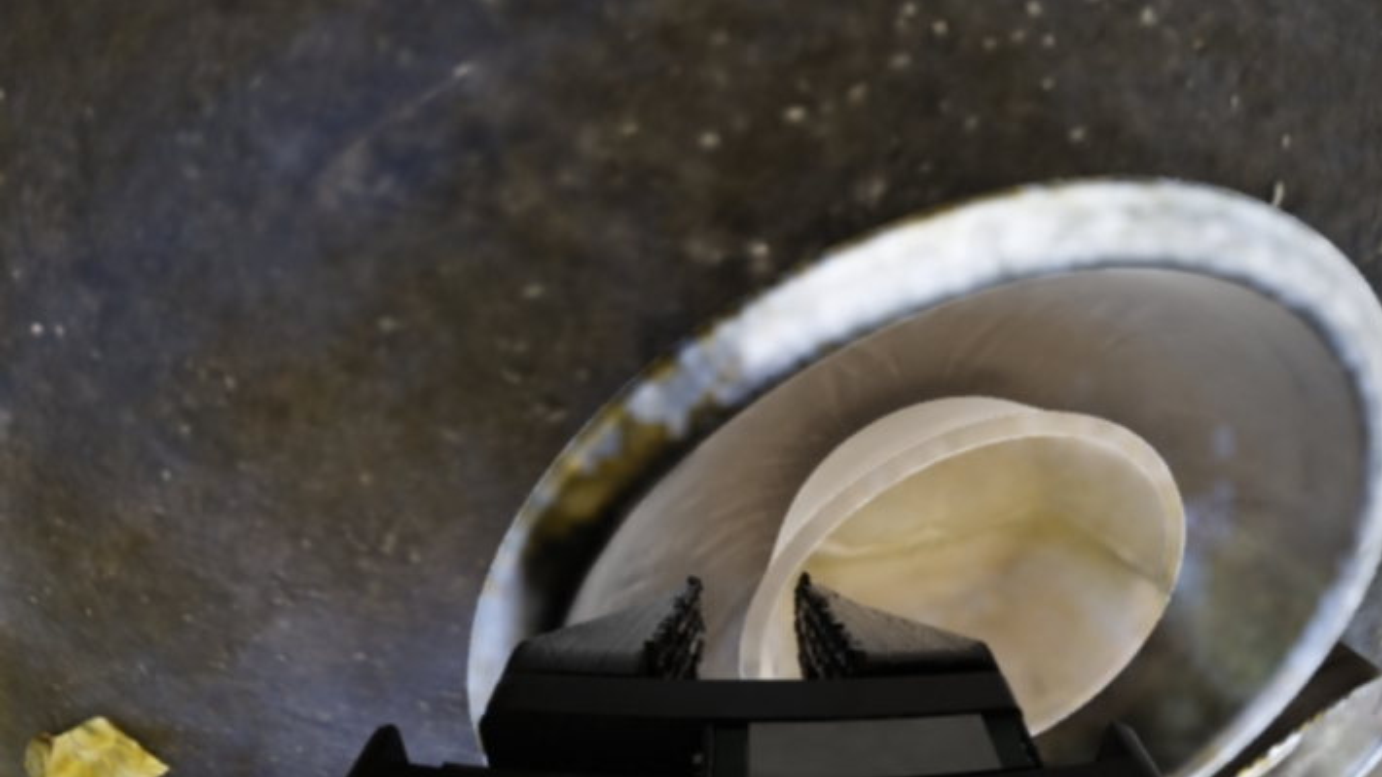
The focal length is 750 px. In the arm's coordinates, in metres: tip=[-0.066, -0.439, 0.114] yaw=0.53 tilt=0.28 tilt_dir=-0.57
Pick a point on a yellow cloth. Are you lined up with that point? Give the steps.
Yellow cloth: at (102, 764)
Going straight down, the gripper lands at: (738, 546)
Offset right in the picture: about -0.299 m
Offset up in the picture: about -0.123 m
Picture right, in the arm's axes = (cos(yaw), sin(yaw)) = (cos(0.53), sin(0.53)) = (0.863, 0.506)
Picture up, in the arm's axes = (-sin(yaw), cos(yaw)) = (-0.506, 0.863)
Move = offset right * picture right + offset up * picture up = -0.299 * (0.863, 0.506) + (-0.123) * (-0.506, 0.863) = (-0.196, -0.257) m
New position = tip + move = (-0.066, -0.439) + (-0.196, -0.257) = (-0.262, -0.696) m
Length of the move = sqrt((-0.196)^2 + (-0.257)^2) = 0.323 m
Lined up (within 0.02 m)? 0.323 >= 0.02, so no
